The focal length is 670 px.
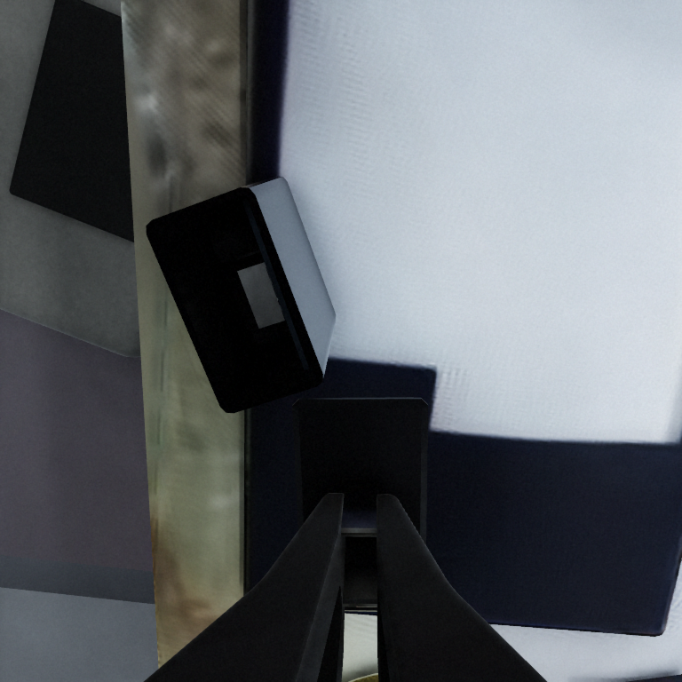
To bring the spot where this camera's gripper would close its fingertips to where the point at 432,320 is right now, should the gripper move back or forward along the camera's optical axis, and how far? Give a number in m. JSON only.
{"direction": "forward", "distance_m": 0.071}

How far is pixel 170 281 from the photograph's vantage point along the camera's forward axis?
0.133m

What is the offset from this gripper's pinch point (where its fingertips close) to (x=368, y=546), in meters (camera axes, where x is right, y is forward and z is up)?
(0.001, 0.003, -0.005)

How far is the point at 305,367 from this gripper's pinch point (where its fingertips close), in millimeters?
41

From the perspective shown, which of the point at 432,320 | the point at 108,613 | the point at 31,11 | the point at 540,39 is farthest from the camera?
the point at 108,613

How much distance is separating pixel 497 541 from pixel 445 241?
93mm

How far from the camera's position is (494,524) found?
0.662ft

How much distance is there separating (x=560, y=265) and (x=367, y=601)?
0.111 meters

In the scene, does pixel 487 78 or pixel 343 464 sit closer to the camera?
pixel 343 464

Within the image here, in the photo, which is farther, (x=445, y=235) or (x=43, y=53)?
(x=43, y=53)

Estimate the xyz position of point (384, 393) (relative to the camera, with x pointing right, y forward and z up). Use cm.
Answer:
(1.2, 19.2, -1.5)

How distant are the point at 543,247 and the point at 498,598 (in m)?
0.110

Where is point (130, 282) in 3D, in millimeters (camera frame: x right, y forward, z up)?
(-222, 702, 61)

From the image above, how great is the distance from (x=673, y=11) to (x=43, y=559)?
3.679ft

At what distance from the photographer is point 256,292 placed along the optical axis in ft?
0.458

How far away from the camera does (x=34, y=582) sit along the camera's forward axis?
1.058 metres

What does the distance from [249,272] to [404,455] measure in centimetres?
5.1

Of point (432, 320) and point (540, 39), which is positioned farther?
point (432, 320)

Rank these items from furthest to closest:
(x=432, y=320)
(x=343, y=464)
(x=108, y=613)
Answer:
(x=108, y=613), (x=432, y=320), (x=343, y=464)

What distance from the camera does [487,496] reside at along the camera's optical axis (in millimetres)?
199

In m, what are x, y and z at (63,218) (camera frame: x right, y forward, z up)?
(-0.285, 0.686, 0.126)

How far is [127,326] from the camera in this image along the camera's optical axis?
716mm

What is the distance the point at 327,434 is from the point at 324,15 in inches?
4.29

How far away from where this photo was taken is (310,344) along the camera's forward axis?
135 millimetres

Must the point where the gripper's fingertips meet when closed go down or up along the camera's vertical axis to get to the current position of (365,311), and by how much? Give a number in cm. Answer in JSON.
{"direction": "up", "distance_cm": 3.9}

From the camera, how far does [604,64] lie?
0.165 meters

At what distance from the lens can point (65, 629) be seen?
0.989 m
